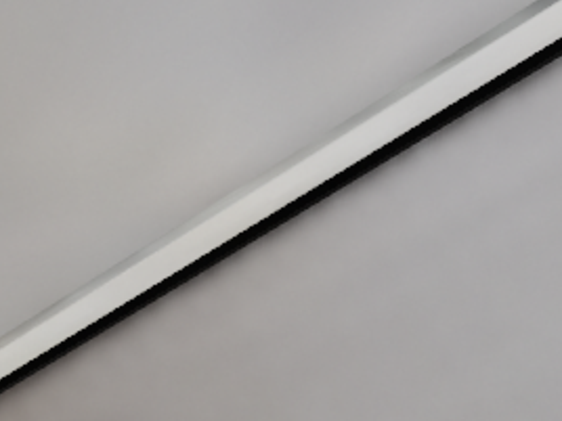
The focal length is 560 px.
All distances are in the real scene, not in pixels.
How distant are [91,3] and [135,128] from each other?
0.16m

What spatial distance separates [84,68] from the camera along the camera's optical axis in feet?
1.46

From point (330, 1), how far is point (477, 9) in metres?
0.21

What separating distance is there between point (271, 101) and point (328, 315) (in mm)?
298

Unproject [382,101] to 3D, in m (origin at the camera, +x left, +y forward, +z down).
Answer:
(-0.123, 0.708, -0.136)

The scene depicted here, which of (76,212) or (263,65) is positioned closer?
(263,65)

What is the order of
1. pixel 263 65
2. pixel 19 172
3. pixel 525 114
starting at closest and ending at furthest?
pixel 19 172 → pixel 263 65 → pixel 525 114

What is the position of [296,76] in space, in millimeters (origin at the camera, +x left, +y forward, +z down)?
(-15, 593, -143)

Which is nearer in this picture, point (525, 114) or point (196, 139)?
point (196, 139)

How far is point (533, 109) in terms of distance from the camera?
29.63 inches

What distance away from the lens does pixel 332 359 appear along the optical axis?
727 mm

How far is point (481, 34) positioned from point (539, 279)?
295 mm

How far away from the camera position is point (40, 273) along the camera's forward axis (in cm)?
67.9

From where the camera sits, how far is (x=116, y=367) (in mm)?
810

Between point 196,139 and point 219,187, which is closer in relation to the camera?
point 196,139

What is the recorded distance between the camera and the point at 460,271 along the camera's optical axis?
716 millimetres

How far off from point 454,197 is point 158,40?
449mm

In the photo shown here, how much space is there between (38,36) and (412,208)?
519 millimetres

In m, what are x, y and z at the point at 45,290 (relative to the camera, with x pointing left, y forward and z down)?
(0.318, 0.718, 0.108)

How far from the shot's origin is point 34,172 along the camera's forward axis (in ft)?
1.71

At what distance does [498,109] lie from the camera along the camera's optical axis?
766 mm

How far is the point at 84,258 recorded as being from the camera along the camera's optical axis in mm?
699

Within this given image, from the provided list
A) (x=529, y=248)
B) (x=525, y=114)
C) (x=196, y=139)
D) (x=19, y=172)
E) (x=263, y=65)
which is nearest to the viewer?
(x=19, y=172)
